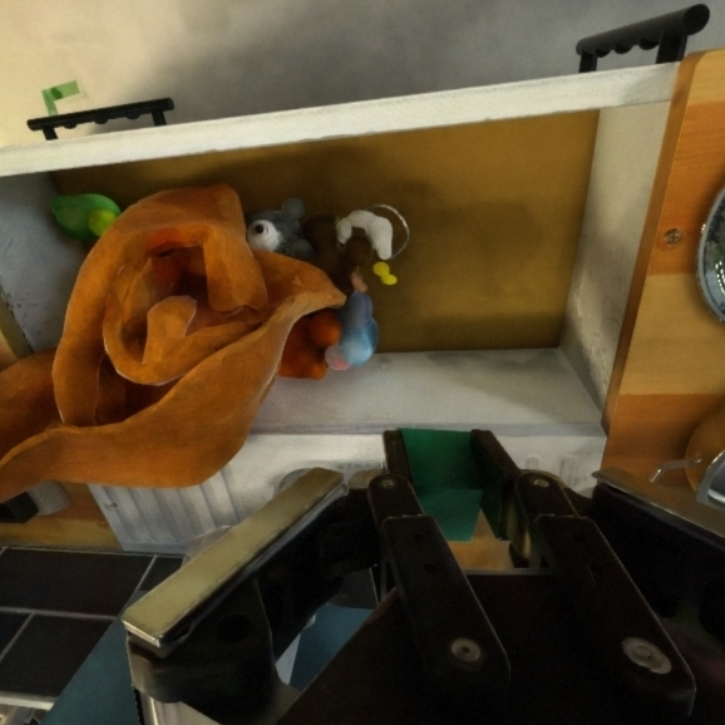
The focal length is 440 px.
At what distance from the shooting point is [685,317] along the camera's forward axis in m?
0.19

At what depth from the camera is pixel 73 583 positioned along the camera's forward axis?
31.5cm

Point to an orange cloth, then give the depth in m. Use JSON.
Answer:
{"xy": [141, 296], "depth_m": 0.218}

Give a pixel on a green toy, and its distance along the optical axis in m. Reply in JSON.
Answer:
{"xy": [83, 226], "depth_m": 0.258}

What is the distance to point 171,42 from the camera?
2.126 feet

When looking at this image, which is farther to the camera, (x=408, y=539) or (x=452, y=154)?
(x=452, y=154)

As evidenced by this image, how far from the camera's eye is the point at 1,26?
2.166 ft

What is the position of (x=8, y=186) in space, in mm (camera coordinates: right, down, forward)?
(-203, -101, 248)

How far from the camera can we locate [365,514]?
0.380ft

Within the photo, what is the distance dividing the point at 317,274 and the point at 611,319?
0.16 meters

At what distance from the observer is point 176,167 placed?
0.881ft

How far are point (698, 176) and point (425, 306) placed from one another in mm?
167

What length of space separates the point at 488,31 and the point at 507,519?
696 mm

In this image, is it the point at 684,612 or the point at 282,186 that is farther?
the point at 282,186

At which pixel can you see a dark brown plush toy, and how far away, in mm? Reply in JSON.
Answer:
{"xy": [331, 241], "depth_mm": 254}

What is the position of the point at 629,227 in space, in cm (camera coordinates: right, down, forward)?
(12.2, -6.2, 20.6)

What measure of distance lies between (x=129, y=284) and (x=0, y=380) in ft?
0.38

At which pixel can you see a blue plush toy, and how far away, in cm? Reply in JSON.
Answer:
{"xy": [359, 341], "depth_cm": 28.1}

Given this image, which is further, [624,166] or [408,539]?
[624,166]

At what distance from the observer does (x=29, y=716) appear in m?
0.96

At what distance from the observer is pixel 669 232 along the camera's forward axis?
176 mm
